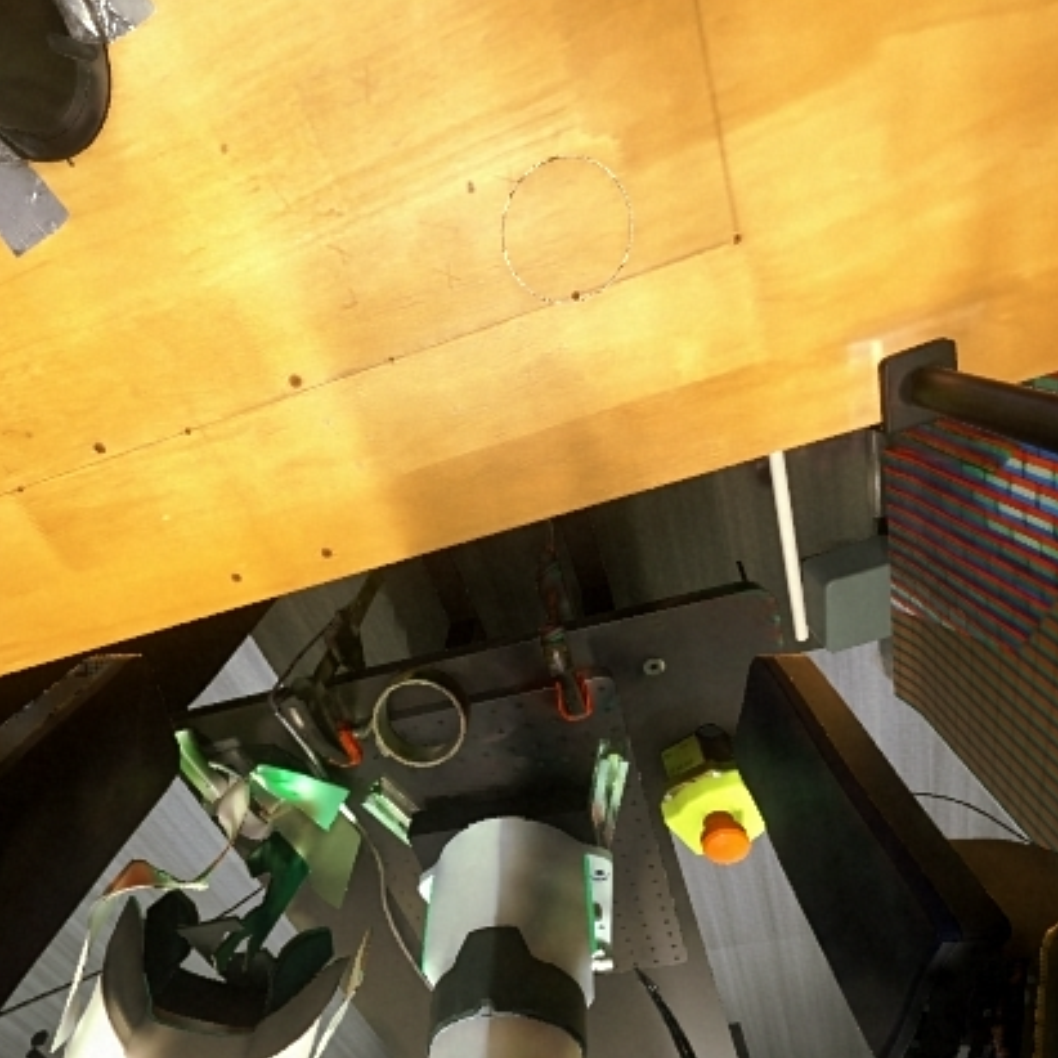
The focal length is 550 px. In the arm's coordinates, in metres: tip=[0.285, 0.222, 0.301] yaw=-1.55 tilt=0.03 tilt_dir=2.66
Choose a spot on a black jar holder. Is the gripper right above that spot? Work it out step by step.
Black jar holder: at (19, 34)
Going straight down, the gripper lands at: (518, 369)
Error right in the image ≈ -0.238 m
Error up in the image ≈ 0.164 m
Image right, in the arm's axes = (cos(yaw), sin(yaw)) = (cos(-1.55), sin(-1.55)) = (0.021, -1.000)
Image up, in the arm's axes = (-sin(yaw), cos(yaw)) = (1.000, 0.021)
Move = error right × image right + error up × image up = -0.238 × (0.021, -1.000) + 0.164 × (1.000, 0.021) = (0.159, 0.241) m
Goal = tip + move = (0.285, 0.222) + (0.159, 0.241) = (0.444, 0.463) m
Length of the move = √(0.159² + 0.241²) = 0.289 m
Lined up (within 0.02 m)? 0.289 ≥ 0.02, so no
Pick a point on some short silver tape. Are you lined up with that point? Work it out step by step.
Short silver tape: at (101, 16)
Going straight down, the gripper lands at: (518, 369)
Error right in the image ≈ -0.221 m
Error up in the image ≈ 0.184 m
Image right, in the arm's axes = (cos(yaw), sin(yaw)) = (cos(-1.55), sin(-1.55)) = (0.021, -1.000)
Image up, in the arm's axes = (-sin(yaw), cos(yaw)) = (1.000, 0.021)
Move = error right × image right + error up × image up = -0.221 × (0.021, -1.000) + 0.184 × (1.000, 0.021) = (0.179, 0.225) m
Goal = tip + move = (0.285, 0.222) + (0.179, 0.225) = (0.464, 0.447) m
Length of the move = √(0.179² + 0.225²) = 0.288 m
Lined up (within 0.02 m)? 0.288 ≥ 0.02, so no
